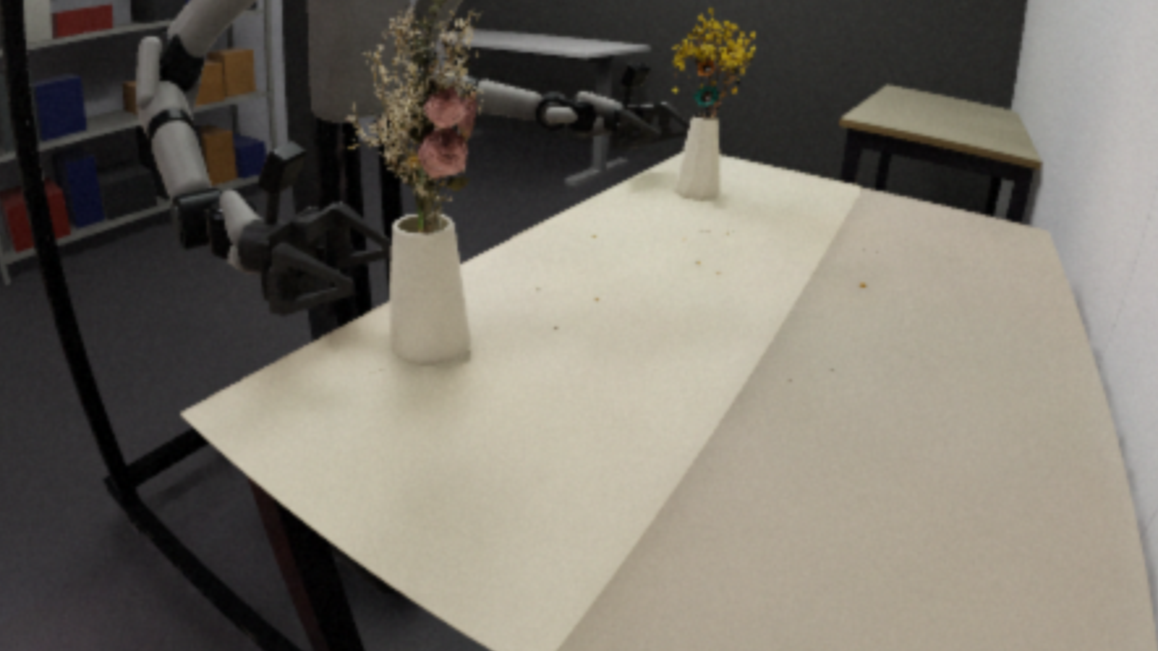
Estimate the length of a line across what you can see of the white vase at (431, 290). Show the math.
Actual span ≈ 6.8 cm
Endpoints: (390, 290), (462, 290)
Apparent span = 462 − 390 = 72 px
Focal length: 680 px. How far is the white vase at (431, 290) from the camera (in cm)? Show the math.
Distance from the camera = focal length × actual span ÷ apparent span = 680 × 6.8 ÷ 72 = 64.2 cm
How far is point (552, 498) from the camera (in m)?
0.46
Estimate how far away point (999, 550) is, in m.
0.41
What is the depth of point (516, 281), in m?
0.79
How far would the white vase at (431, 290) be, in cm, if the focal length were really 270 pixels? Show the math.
Distance from the camera = focal length × actual span ÷ apparent span = 270 × 6.8 ÷ 72 = 25.5 cm
